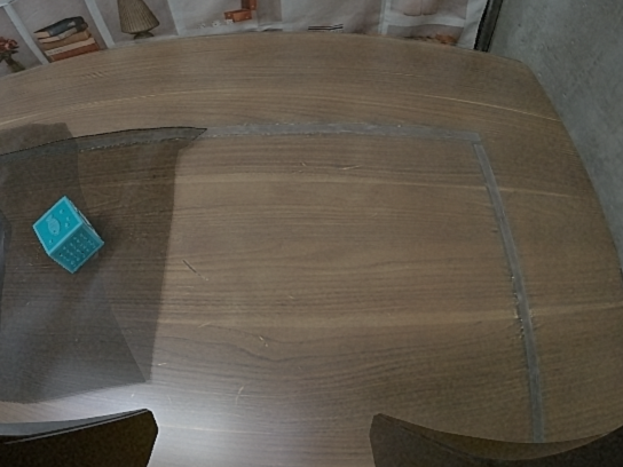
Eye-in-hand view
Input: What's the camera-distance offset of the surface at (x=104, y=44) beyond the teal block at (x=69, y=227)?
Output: 9 inches.
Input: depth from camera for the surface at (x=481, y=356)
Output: 13 inches.
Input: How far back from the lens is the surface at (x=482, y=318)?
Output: 14 inches.
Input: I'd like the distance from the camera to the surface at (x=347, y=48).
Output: 22 inches.
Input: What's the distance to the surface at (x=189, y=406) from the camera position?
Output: 12 inches.
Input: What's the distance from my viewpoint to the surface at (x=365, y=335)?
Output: 14 inches.
